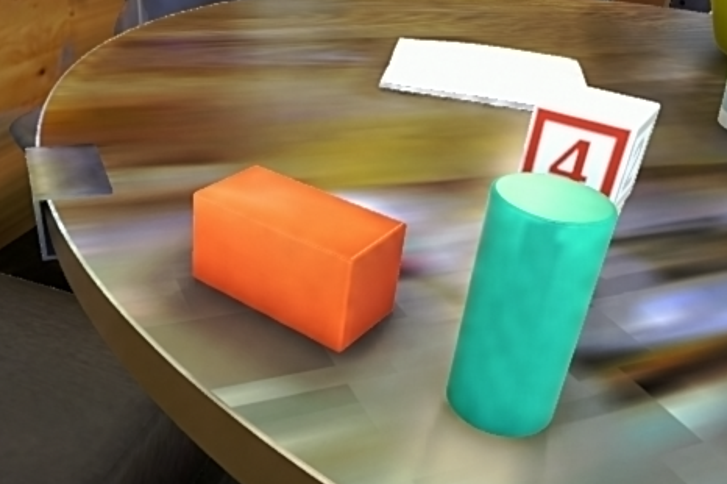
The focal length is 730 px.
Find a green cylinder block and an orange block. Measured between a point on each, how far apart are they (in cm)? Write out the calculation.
Green cylinder block: pixel (496, 384), depth ≈ 17.5 cm
Orange block: pixel (298, 281), depth ≈ 20.7 cm
Offset across the image ≈ 5.4 cm
Depth offset = 20.7 - 17.5 = 3.2 cm
Total distance = sqrt(offset across the image^2 + depth offset^2) = sqrt(5.4^2 + 3.2^2) = 6.3 cm
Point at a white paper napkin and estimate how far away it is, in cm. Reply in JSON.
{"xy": [506, 75], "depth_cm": 46.0}
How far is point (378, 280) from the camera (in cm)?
21.0
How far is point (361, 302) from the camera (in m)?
0.206
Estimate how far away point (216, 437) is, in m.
0.195
